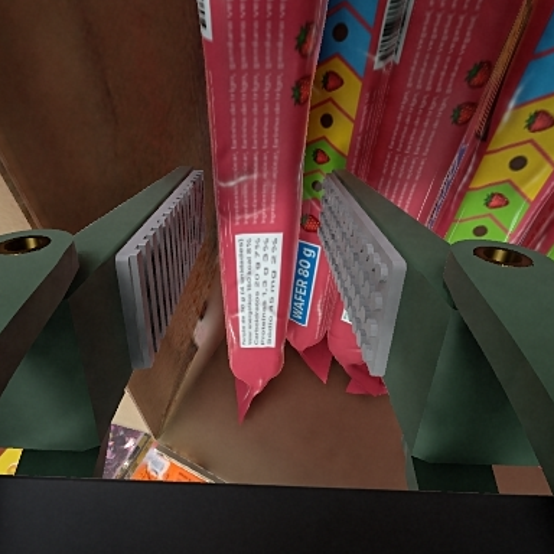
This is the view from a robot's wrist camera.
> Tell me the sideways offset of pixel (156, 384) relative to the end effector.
left by 1.9 inches
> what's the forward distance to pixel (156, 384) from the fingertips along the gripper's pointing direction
~0.6 inches
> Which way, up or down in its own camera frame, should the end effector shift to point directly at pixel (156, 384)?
down
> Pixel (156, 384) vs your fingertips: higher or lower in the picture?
lower
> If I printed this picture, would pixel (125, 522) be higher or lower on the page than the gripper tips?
lower
